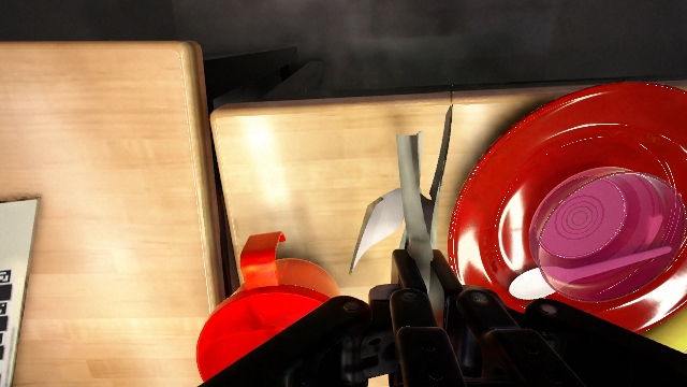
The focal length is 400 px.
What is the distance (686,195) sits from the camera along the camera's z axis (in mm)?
351

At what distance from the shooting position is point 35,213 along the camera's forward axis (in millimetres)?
353

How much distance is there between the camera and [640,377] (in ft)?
0.309

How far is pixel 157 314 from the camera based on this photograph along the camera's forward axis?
40.1 centimetres

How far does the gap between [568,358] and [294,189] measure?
0.874 ft

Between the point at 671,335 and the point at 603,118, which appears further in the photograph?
the point at 671,335

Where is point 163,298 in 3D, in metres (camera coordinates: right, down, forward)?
(-0.178, 0.104, 0.394)

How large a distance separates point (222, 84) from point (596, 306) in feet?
1.475

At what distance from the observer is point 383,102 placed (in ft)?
1.084

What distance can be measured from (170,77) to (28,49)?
109 millimetres

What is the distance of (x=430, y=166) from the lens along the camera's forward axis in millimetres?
348

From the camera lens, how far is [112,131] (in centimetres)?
33.4

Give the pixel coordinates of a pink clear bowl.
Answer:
(598, 253)

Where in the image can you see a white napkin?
[397,202]

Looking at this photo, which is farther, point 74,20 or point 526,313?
point 74,20

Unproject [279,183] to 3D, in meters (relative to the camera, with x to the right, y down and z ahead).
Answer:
(-0.057, -0.009, 0.352)

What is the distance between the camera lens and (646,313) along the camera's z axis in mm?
382

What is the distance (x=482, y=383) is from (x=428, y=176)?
273 millimetres

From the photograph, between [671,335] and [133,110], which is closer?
[133,110]
